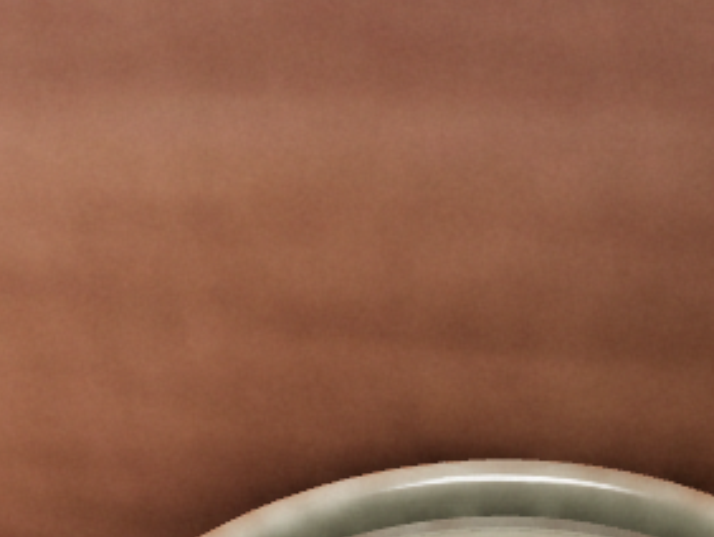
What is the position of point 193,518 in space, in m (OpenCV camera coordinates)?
(-0.013, 0.019, 0.123)

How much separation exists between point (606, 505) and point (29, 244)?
0.146 feet

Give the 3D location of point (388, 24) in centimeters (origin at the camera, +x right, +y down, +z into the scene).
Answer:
(0.2, -1.5, 9.7)

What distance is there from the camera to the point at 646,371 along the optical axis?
10.3 cm

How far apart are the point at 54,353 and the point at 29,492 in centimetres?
1.5

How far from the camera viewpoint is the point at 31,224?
114 mm

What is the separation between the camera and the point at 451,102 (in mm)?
99

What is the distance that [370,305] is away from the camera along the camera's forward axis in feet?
0.354

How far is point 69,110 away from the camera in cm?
10.8

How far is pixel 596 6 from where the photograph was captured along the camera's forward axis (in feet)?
0.303

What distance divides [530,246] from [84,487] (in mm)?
44

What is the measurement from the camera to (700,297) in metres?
0.099

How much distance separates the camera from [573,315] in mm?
103

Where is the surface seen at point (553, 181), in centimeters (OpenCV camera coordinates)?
(1.2, -0.5, 9.9)

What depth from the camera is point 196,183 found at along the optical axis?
10.8cm
